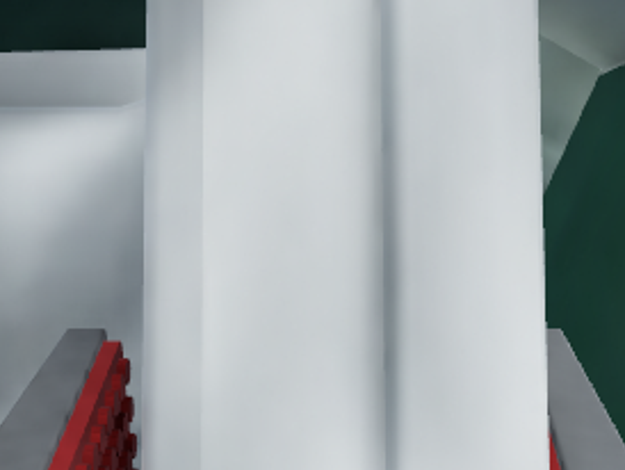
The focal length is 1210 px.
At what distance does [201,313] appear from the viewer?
10.3 cm

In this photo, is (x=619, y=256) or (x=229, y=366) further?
(x=619, y=256)

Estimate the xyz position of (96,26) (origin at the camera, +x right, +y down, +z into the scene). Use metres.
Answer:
(-0.045, -0.043, 0.255)

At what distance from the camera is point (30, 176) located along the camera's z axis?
0.180m

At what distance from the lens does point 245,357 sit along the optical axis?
0.341 feet

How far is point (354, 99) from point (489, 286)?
2.2cm

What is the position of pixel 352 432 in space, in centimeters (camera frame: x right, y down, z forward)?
(0.4, 1.8, 10.8)

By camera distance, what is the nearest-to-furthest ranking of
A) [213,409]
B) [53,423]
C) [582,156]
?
1. [213,409]
2. [53,423]
3. [582,156]

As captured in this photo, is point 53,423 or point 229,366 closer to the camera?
point 229,366

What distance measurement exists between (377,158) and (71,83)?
0.385ft

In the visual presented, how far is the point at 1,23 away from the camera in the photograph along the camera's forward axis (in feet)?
0.823

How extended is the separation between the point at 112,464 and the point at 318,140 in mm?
47

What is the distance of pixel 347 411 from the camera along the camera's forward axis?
0.108m

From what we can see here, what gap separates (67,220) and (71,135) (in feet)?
0.042

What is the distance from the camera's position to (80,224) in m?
0.179

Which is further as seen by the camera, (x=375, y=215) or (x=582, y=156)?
(x=582, y=156)

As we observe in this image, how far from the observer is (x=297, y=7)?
0.364 ft

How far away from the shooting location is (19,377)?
17.6 centimetres

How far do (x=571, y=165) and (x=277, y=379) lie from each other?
18.1 cm

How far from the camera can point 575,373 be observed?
13.2cm

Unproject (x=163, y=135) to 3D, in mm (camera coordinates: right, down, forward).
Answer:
(-13, -9, 108)

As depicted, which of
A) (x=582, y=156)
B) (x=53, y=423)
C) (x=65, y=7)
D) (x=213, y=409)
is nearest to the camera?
(x=213, y=409)
